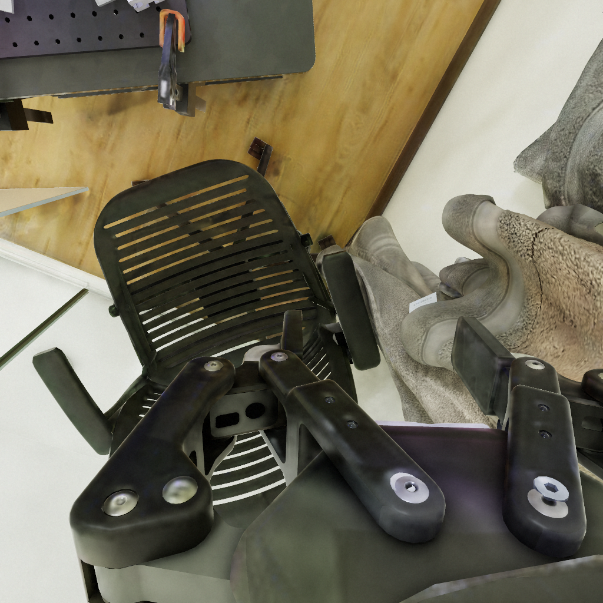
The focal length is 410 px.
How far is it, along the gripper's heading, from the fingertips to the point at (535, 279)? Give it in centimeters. 21.3 centimeters
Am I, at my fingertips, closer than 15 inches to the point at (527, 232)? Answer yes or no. Yes
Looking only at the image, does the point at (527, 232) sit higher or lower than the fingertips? Higher
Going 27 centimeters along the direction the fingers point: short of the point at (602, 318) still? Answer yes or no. No
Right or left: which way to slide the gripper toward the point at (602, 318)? Right
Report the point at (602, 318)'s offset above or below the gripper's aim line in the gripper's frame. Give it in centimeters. Down 5.2 centimeters
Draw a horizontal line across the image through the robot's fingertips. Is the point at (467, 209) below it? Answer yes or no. No
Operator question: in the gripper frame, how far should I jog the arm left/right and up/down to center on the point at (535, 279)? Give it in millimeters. Right 189 millimeters, down 47 millimeters
